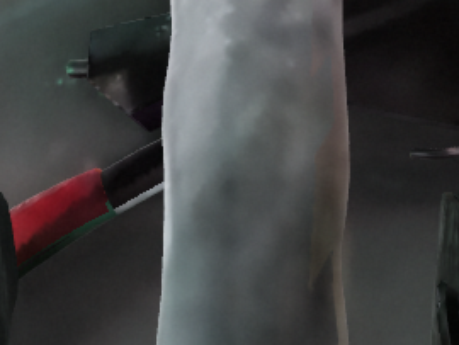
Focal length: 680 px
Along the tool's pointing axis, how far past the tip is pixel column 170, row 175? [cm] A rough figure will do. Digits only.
2

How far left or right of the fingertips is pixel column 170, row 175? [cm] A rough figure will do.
1 left

